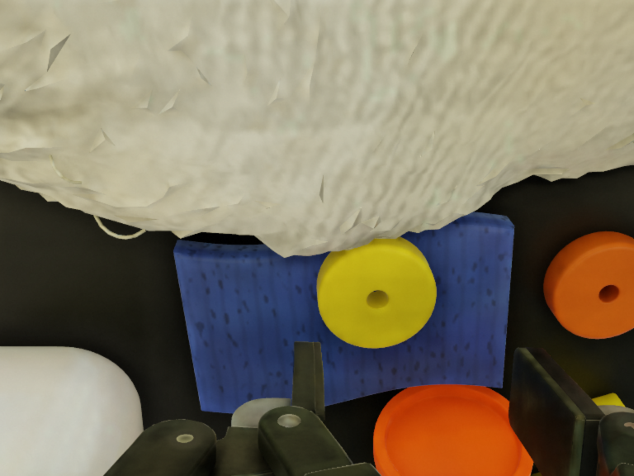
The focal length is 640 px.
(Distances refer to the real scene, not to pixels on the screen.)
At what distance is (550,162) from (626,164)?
0.089ft

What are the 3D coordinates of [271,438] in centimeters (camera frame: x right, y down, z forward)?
(-0.8, 3.5, 11.3)

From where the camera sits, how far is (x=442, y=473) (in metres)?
0.207

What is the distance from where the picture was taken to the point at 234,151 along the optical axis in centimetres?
15.9

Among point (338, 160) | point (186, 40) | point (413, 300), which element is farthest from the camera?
point (413, 300)

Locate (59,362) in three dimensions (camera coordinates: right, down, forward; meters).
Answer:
(-0.081, 0.039, 0.202)

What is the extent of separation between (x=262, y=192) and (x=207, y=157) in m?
0.017

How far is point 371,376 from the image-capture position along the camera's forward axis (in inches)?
8.63

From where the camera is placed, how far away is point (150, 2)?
142mm

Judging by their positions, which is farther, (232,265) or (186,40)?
(232,265)

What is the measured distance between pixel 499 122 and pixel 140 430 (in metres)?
0.153

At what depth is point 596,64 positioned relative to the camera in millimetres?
164

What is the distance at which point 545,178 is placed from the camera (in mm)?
204

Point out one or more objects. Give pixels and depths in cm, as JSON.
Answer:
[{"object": "yellow disc", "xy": [360, 271], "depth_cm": 19.0}]

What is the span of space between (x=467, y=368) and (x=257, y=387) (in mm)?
72

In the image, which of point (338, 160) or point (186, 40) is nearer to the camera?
point (186, 40)

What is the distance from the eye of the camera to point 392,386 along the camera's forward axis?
0.726 feet

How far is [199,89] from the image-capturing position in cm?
15.1
